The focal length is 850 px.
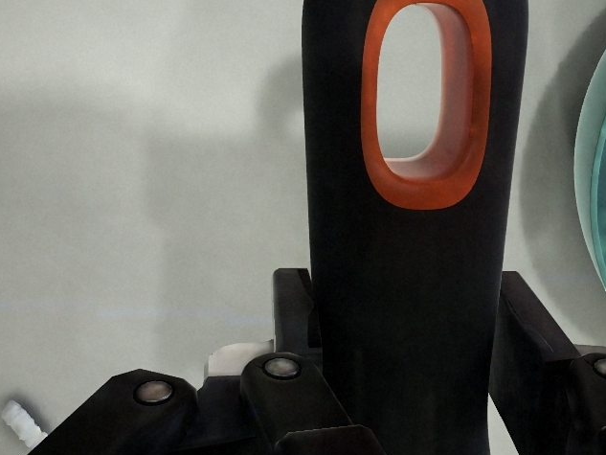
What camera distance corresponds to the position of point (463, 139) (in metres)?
0.14

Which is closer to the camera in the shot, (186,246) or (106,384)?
(106,384)

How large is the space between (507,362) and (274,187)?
18.8 centimetres

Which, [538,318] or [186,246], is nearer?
[538,318]

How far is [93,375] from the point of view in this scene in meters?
0.36

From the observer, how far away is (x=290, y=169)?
0.33m

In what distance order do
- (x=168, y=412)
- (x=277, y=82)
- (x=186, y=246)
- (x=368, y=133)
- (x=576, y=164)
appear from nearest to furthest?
(x=168, y=412) → (x=368, y=133) → (x=576, y=164) → (x=277, y=82) → (x=186, y=246)

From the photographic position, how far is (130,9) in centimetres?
30.7

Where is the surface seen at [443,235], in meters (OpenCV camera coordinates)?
(0.023, 0.001, 0.139)

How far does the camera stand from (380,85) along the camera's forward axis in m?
0.32

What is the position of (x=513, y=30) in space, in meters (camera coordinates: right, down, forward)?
(0.033, -0.031, 0.136)

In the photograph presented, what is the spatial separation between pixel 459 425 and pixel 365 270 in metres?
0.03

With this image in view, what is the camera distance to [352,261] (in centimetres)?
14.2

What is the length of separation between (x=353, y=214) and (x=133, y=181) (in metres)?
0.20

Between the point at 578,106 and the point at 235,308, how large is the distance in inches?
6.10

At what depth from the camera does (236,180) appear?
32.9cm

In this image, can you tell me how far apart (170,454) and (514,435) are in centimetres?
6.6

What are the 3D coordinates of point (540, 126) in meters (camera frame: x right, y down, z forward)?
(0.090, -0.038, 0.326)

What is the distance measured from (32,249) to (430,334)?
231mm

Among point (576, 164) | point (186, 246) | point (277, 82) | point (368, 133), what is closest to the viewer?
point (368, 133)

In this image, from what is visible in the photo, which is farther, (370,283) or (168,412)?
(370,283)

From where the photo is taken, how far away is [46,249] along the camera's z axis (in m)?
0.34

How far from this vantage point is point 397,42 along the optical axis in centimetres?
31.4
